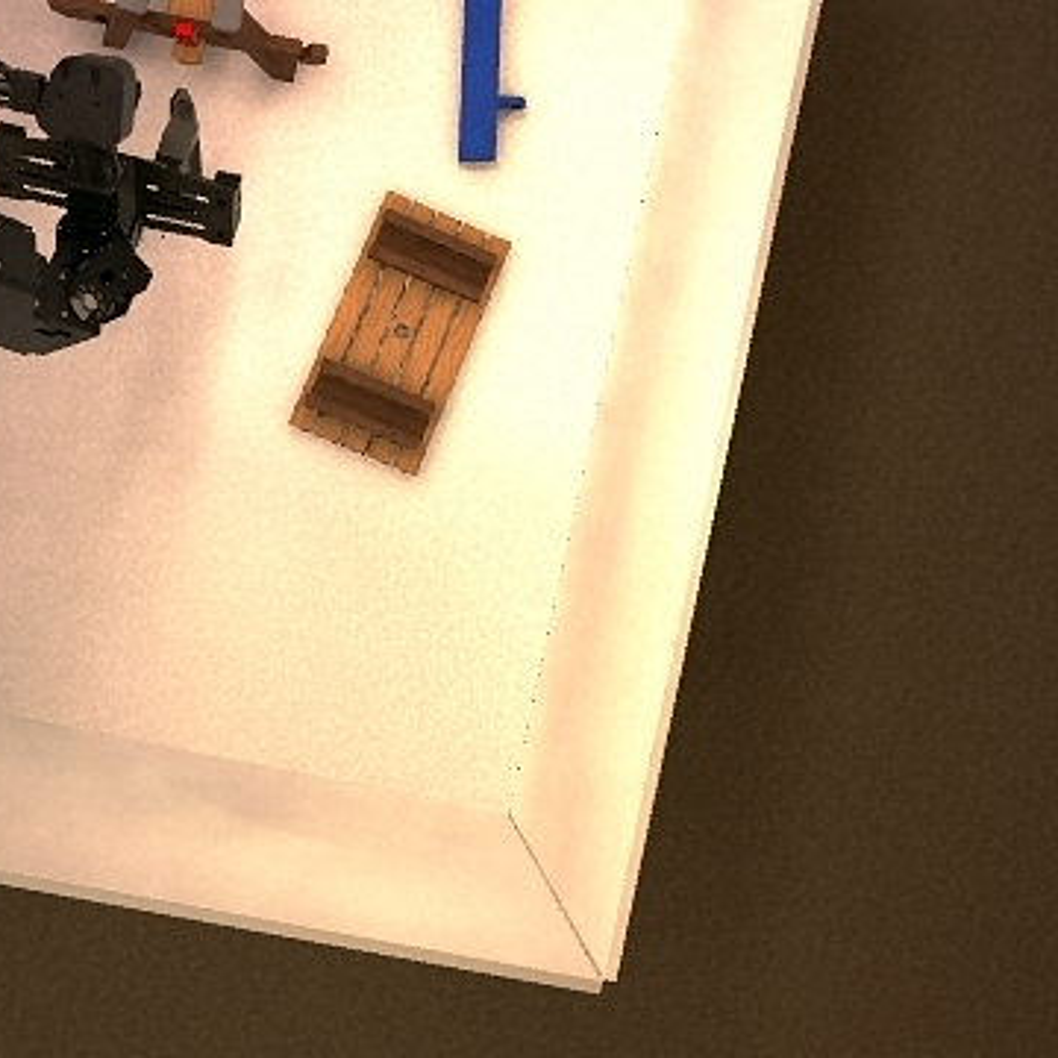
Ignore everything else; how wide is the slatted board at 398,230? approx. 9.9 cm
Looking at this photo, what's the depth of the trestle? approx. 91.9 cm
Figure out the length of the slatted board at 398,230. approx. 19.0 cm
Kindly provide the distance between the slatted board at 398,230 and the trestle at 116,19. approx. 23.8 cm
